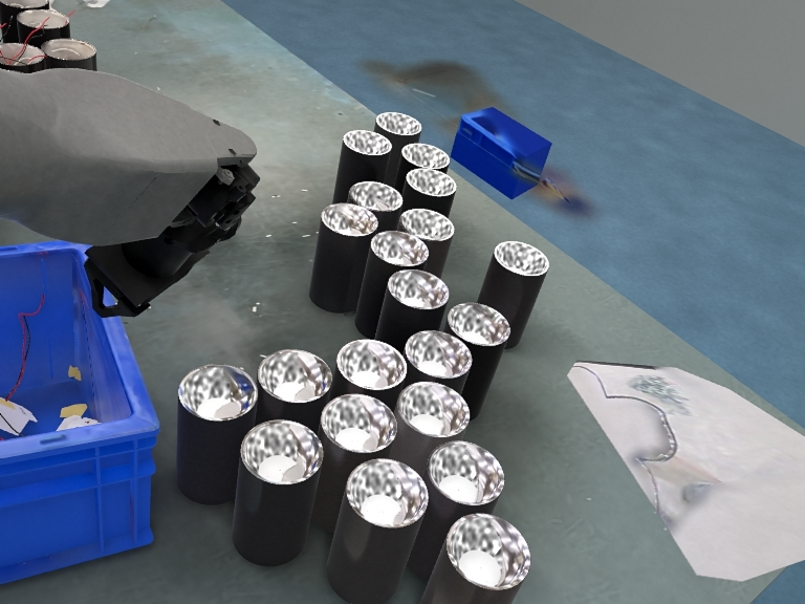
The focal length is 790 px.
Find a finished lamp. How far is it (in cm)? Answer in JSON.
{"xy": [375, 537], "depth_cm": 81.7}
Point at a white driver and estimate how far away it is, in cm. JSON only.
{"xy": [22, 417], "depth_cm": 96.9}
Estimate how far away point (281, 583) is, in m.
0.906
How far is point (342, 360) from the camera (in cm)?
99.5
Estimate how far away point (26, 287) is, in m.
0.947
